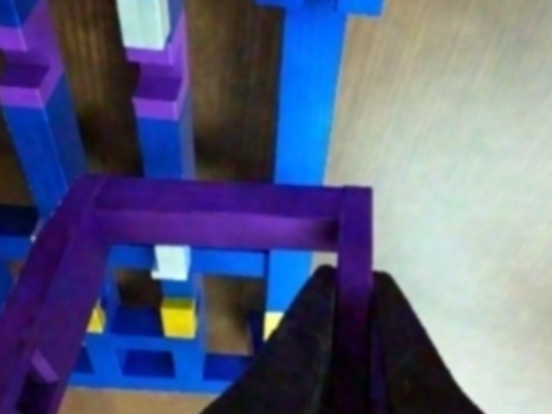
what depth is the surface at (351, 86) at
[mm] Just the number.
168
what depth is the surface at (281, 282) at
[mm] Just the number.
191
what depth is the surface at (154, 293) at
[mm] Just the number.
260
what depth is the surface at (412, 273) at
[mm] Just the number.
236
